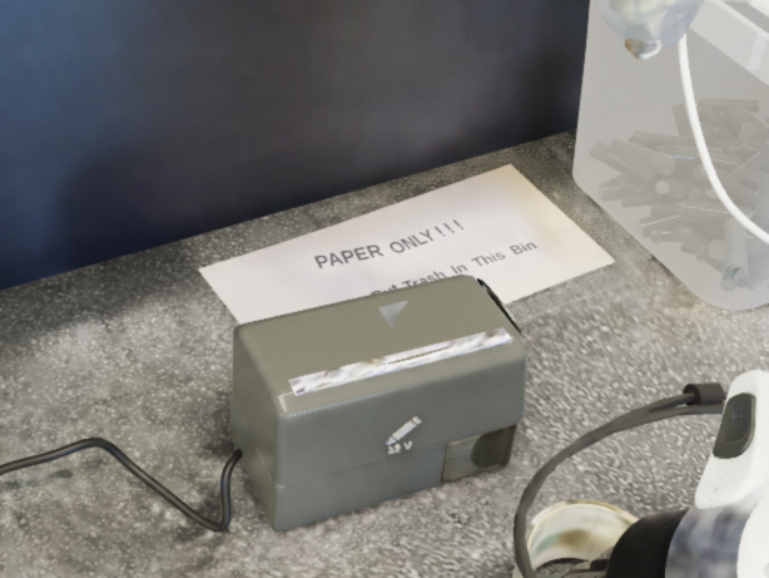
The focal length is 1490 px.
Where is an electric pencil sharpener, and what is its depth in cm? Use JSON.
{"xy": [312, 413], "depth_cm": 81.0}
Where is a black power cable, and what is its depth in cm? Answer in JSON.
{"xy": [19, 463], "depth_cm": 84.6}
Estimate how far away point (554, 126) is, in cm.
116.7
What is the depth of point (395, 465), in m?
0.861
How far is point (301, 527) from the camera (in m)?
0.863
